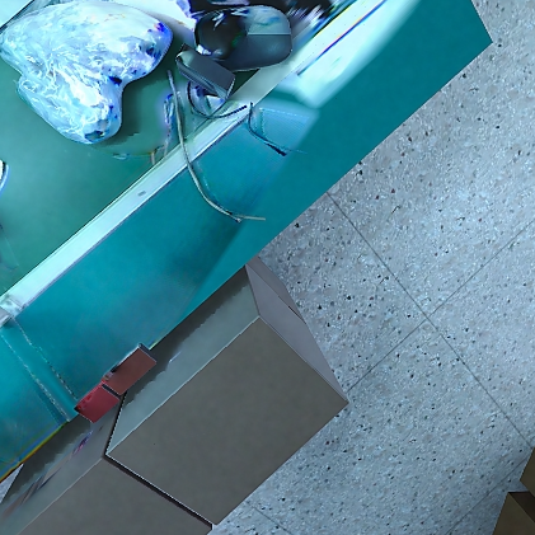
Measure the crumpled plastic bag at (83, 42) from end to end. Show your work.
True span ≈ 27.9 cm
Edges: (39, 114), (109, 1)
Span in pixels = √((109 - 39)² + (114 - 1)²) = 133 px
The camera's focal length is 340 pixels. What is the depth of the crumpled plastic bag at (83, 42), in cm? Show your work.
Distance = focal length · true span / span in pixels = 340 · 27.9 / 133 = 71.3 cm
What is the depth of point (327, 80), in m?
0.885
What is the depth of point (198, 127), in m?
0.840
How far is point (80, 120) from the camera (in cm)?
73.2
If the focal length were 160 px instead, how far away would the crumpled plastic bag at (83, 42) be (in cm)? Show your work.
Distance = focal length · true span / span in pixels = 160 · 27.9 / 133 = 33.6 cm
